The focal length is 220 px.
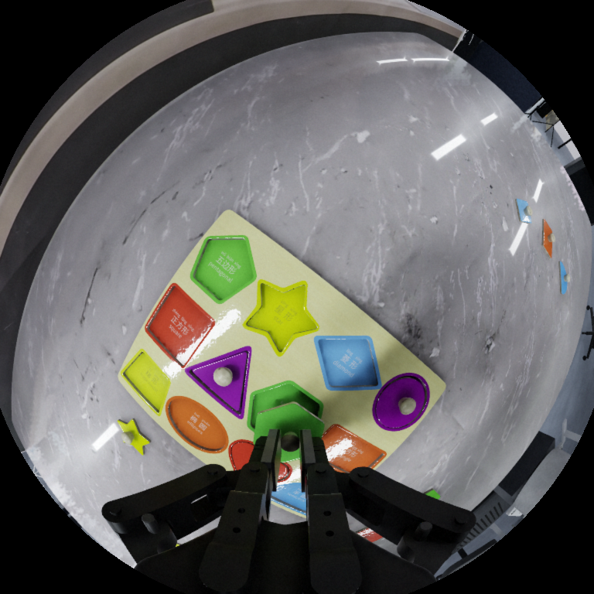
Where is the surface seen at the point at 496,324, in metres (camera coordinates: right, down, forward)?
(0.190, 0.026, 0.146)

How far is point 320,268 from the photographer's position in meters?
0.151

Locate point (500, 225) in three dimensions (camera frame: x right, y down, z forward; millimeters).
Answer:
(216, -76, 152)

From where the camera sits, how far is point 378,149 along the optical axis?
0.157 meters

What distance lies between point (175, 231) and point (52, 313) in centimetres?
22.8

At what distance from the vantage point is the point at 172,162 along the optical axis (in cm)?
15.9

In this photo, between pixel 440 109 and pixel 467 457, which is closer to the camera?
pixel 467 457

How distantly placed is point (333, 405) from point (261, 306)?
8.6 centimetres

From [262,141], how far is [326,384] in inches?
8.10

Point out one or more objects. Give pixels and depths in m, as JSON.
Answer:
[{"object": "puzzle board", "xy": [332, 352], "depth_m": 0.145}]

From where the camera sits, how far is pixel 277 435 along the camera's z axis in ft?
0.352

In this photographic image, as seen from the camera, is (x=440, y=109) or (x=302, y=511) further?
(x=440, y=109)

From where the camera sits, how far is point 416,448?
140 millimetres

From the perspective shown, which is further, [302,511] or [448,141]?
[448,141]

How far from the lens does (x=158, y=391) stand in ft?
0.471

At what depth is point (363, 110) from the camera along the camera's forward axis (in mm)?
161

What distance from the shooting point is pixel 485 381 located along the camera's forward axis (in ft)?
0.467

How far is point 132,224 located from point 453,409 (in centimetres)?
33.8
